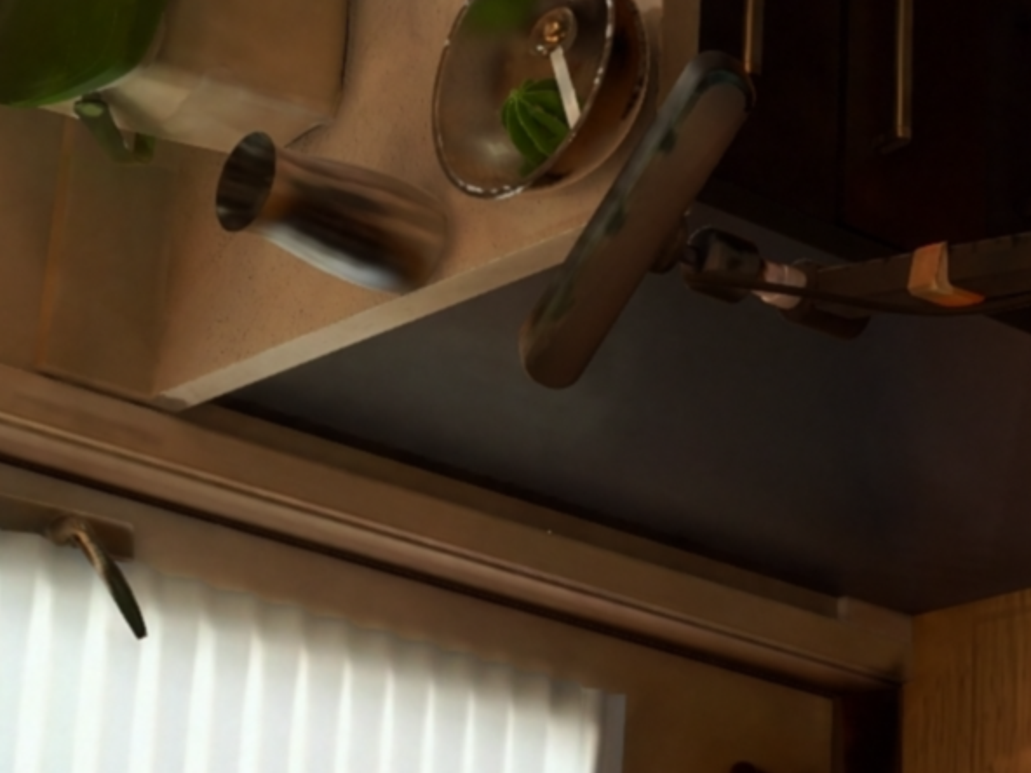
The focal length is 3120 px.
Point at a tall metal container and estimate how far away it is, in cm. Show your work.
Pixel: (354, 228)
Edge pixels: (219, 177), (443, 252)
Span in pixels = √((443 - 219)² + (252 - 177)²) = 236 px
Real span ≈ 17.4 cm
Depth = focal length · real span / span in pixels = 3120 · 17.4 / 236 = 230.0 cm
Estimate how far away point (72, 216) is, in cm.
258.9
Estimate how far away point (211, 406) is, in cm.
265.7
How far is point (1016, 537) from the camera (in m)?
2.870
